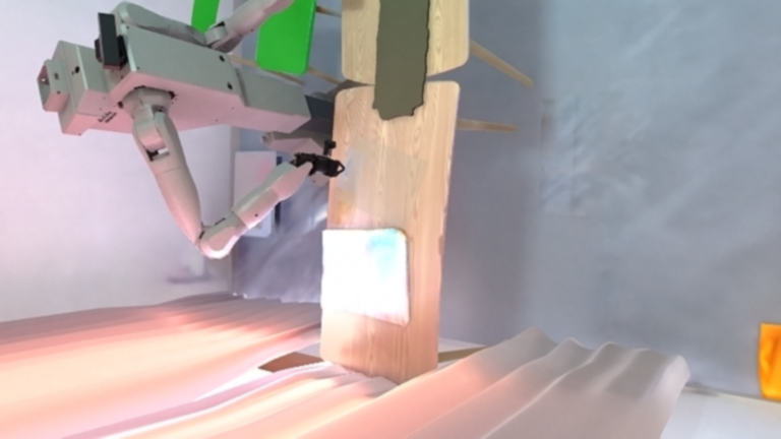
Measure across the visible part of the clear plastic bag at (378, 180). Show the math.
Physical size ≈ 28.5 cm
Opposite edges: (367, 213), (391, 147)
Size in pixels = sqrt((391 - 367)^2 + (213 - 147)^2) = 70 px
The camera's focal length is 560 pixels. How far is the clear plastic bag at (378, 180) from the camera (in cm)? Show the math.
Depth = focal length * physical size / size in pixels = 560 * 28.5 / 70 = 228.0 cm
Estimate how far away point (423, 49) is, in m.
2.139
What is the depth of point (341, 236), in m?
2.357
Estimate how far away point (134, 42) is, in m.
1.789
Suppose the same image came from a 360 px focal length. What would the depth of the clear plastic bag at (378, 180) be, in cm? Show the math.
Depth = focal length * physical size / size in pixels = 360 * 28.5 / 70 = 146.6 cm
